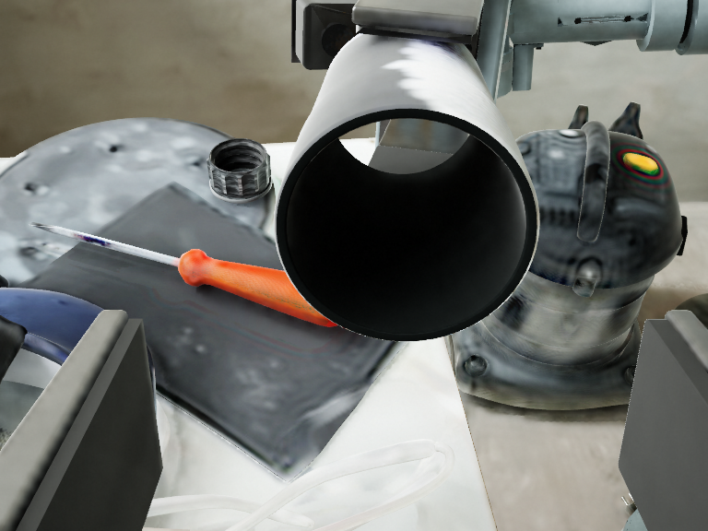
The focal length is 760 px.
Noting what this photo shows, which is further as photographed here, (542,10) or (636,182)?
(636,182)

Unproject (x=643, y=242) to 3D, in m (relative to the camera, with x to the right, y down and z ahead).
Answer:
(0.427, -0.033, 1.126)

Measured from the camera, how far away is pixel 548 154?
3.842ft

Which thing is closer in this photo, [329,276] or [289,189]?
[289,189]

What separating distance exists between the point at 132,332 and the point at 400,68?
3.13 inches

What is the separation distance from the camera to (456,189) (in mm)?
204

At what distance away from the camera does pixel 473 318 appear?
154 millimetres

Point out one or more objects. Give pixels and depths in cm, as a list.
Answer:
- black tube [407,259]: 18.4 cm
- black hose end cuff [243,190]: 54.6 cm
- red screwdriver [276,287]: 46.1 cm
- clear safety glasses [441,455]: 38.5 cm

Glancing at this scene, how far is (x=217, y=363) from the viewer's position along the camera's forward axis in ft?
1.492

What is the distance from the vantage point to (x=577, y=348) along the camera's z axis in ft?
4.188

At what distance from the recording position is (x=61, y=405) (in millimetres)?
92

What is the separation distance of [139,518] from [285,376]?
1.116ft

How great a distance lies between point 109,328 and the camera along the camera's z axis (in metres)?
0.108

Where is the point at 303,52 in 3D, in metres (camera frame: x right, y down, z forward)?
(-0.018, -0.078, 0.280)

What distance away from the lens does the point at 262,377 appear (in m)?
0.449

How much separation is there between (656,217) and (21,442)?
3.785 ft

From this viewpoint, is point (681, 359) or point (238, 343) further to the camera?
point (238, 343)

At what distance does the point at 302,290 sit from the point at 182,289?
35.3 cm
